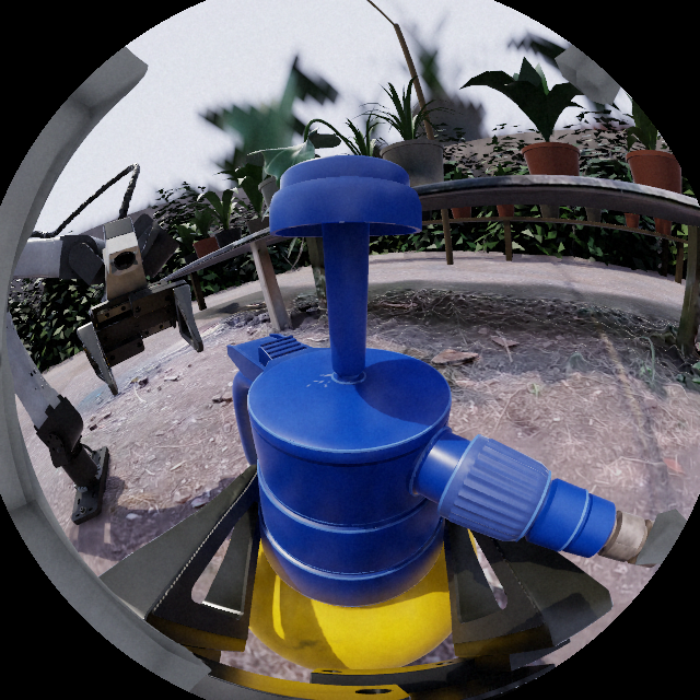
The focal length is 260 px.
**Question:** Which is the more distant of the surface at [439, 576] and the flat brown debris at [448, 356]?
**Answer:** flat brown debris at [448, 356]

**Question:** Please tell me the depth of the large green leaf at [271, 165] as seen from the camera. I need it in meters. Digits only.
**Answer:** 0.421

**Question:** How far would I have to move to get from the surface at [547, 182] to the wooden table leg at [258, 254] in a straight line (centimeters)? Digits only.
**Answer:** 91.2

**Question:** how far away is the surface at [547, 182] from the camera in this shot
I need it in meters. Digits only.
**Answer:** 0.295

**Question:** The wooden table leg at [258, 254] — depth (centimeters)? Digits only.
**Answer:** 89.0

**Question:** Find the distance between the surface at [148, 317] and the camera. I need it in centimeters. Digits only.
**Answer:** 22.6

